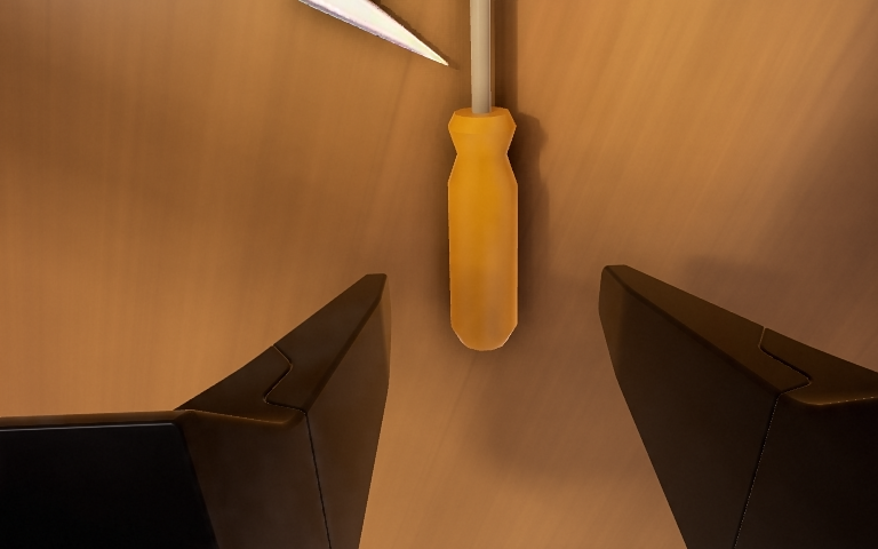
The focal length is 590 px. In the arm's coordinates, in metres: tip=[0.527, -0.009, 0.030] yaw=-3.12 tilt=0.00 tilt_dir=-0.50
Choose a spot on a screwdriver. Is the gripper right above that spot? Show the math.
Screwdriver: at (486, 161)
Going straight down, the gripper lands at: (485, 250)
Offset right in the picture ≈ 0.000 m
Offset up in the picture ≈ 0.019 m
Picture right, in the arm's axes = (cos(yaw), sin(yaw)) = (cos(-3.12), sin(-3.12)) = (-1.000, -0.022)
Picture up, in the arm's axes = (-sin(yaw), cos(yaw)) = (0.022, -1.000)
Move = offset right · picture right + offset up · picture up = 0.000 · (-1.000, -0.022) + 0.019 · (0.022, -1.000) = (0.000, -0.019) m
Goal = tip + move = (0.527, -0.009) + (0.000, -0.019) = (0.527, -0.028) m
Distance to move = √(0.000² + (-0.019)²) = 0.019 m
Lined up (within 0.02 m)? 0.019 < 0.02, so yes
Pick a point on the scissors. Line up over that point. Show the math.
Scissors: at (350, 9)
Going straight down, the gripper lands at: (485, 250)
Offset right in the picture ≈ -0.027 m
Offset up in the picture ≈ 0.050 m
Picture right, in the arm's axes = (cos(yaw), sin(yaw)) = (cos(-3.12), sin(-3.12)) = (-1.000, -0.022)
Picture up, in the arm's axes = (-sin(yaw), cos(yaw)) = (0.022, -1.000)
Move = offset right · picture right + offset up · picture up = -0.027 · (-1.000, -0.022) + 0.050 · (0.022, -1.000) = (0.028, -0.049) m
Goal = tip + move = (0.527, -0.009) + (0.028, -0.049) = (0.555, -0.058) m
Distance to move = √(0.028² + (-0.049)²) = 0.056 m
Lined up before the move (within 0.02 m)? 0.056 ≥ 0.02, so no
